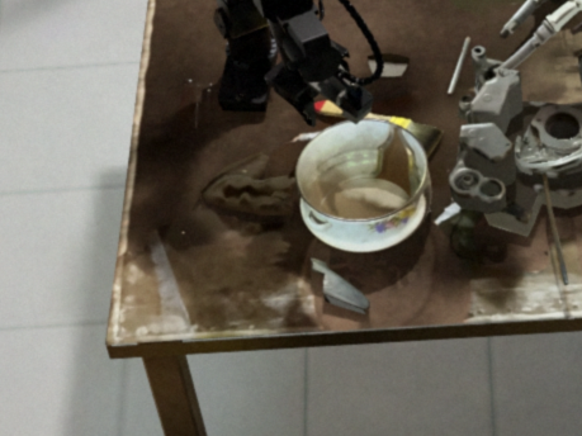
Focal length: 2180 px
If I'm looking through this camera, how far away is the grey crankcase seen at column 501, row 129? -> 2.97 m
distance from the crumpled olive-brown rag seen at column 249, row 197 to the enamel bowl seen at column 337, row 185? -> 0.12 m
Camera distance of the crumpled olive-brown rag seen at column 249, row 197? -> 2.98 m
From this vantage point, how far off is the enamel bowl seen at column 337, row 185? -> 3.00 m
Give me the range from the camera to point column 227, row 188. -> 3.00 m
